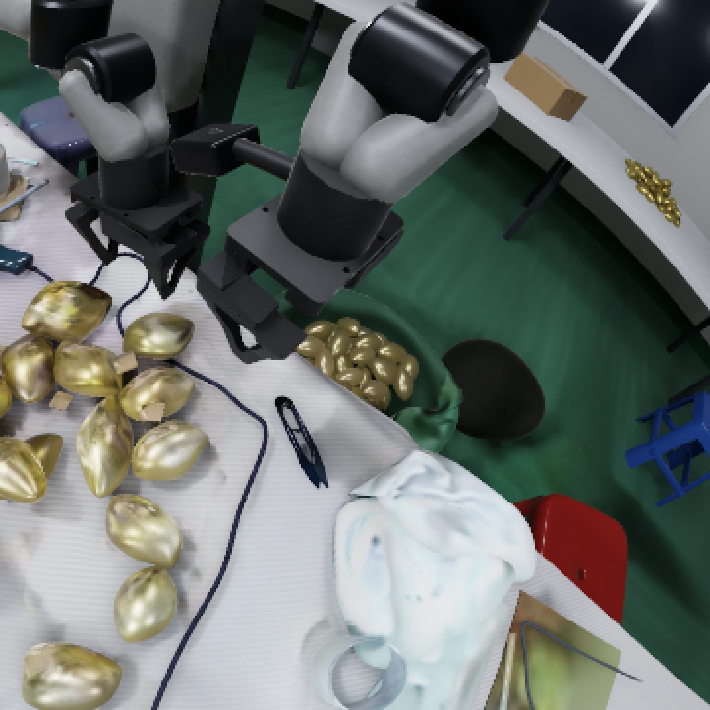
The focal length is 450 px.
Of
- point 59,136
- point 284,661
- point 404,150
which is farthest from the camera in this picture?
point 59,136

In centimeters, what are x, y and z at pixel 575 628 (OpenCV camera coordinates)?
(32.7, 38.1, 50.0)

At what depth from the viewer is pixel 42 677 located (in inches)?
8.95

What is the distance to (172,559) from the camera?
341 mm

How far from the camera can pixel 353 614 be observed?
0.382m

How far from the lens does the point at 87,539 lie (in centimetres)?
34.1

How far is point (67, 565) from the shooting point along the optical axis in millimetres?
320

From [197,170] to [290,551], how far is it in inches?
14.30

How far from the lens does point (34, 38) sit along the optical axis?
7.89 inches

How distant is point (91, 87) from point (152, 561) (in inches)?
15.09

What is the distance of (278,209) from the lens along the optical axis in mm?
234

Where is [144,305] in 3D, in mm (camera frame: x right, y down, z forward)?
(-253, -61, 493)

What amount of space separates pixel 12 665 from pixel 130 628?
13.8 centimetres

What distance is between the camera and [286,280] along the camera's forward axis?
0.216 meters

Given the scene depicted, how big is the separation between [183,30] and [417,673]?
80.5 centimetres

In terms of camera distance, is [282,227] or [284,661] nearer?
[282,227]

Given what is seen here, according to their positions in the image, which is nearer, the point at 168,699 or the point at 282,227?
the point at 282,227

